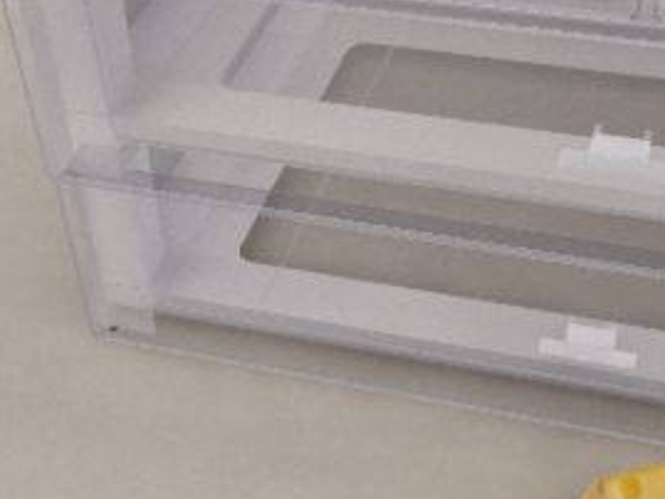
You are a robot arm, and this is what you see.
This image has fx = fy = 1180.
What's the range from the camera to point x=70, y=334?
42.2 cm

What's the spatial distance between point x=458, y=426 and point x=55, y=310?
15.5 cm

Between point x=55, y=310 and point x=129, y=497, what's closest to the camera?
point x=129, y=497

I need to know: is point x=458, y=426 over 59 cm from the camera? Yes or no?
no

